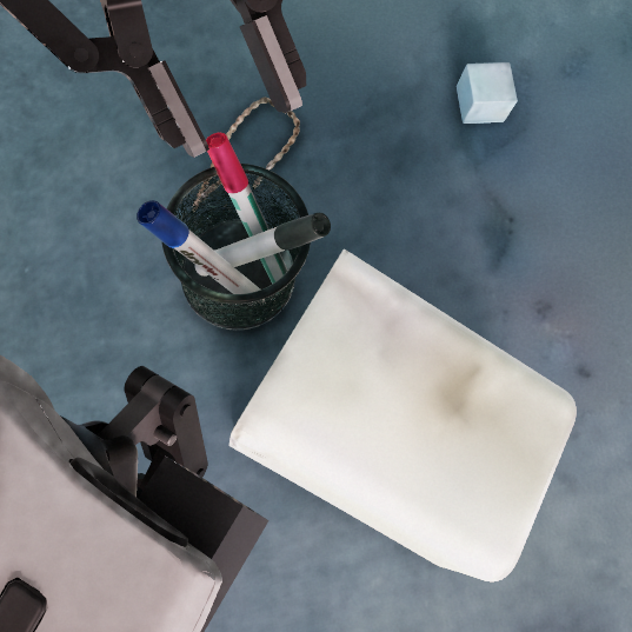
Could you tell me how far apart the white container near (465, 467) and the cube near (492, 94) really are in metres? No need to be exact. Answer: 0.30
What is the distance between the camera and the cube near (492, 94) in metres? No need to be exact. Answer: 0.57
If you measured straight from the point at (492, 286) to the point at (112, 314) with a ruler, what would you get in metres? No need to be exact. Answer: 0.27
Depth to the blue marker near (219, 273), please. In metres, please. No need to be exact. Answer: 0.49
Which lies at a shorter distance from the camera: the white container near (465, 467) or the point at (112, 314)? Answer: white container near (465, 467)
